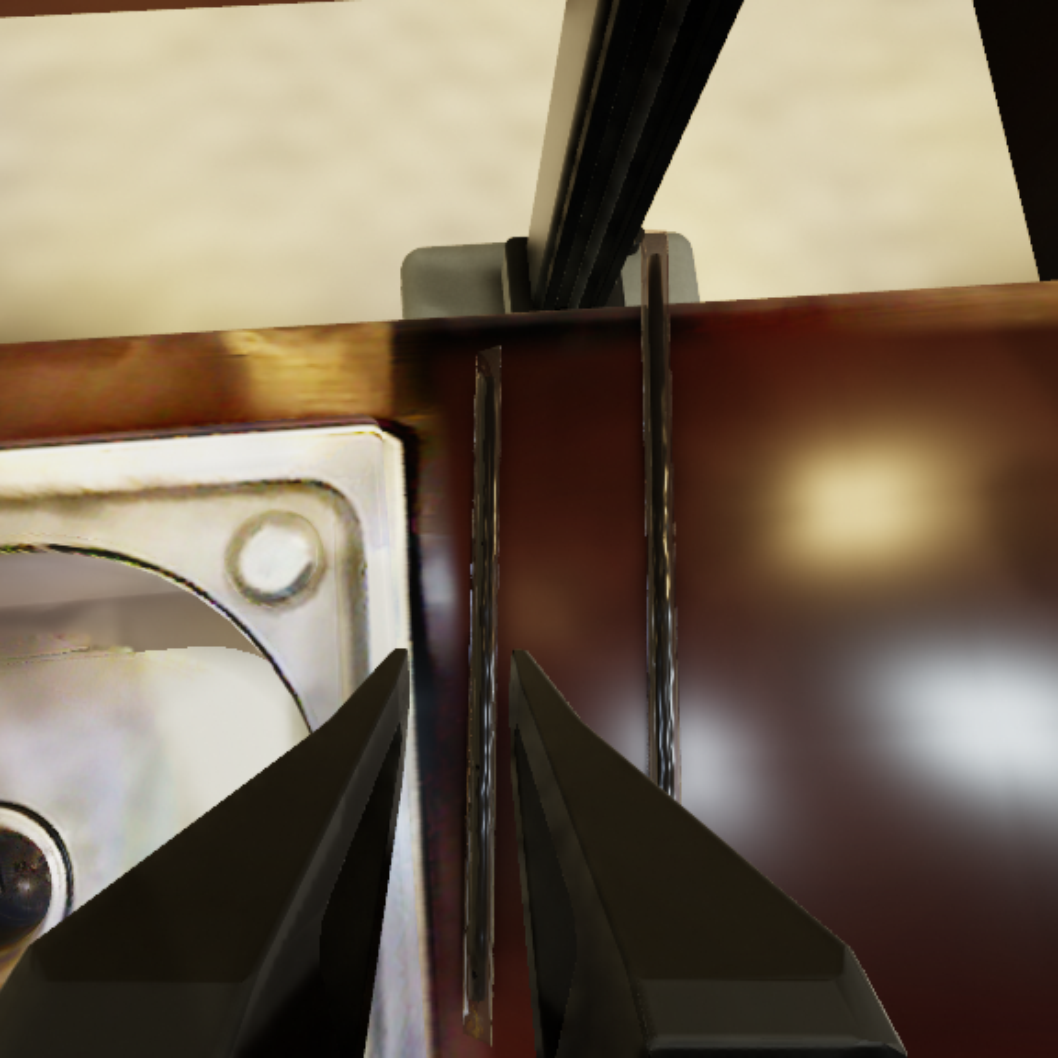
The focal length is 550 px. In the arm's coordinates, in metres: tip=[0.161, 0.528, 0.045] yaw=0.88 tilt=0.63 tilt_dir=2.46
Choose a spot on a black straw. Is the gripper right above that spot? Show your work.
Black straw: pixel (483, 485)
Spot straight below the gripper: (463, 647)
Error right in the picture ≈ 0.006 m
Error up in the picture ≈ 0.056 m
Picture right, in the arm's axes = (cos(yaw), sin(yaw)) = (cos(0.88), sin(0.88)) = (0.637, 0.771)
Picture up, in the arm's axes = (-sin(yaw), cos(yaw)) = (-0.771, 0.637)
Move = error right × picture right + error up × picture up = 0.006 × (0.637, 0.771) + 0.056 × (-0.771, 0.637) = (-0.039, 0.040) m
Goal = tip + move = (0.161, 0.528) + (-0.039, 0.040) = (0.122, 0.568) m
Length of the move = √((-0.039)² + 0.040²) = 0.056 m
Lined up (within 0.02 m)? 0.056 ≥ 0.02, so no
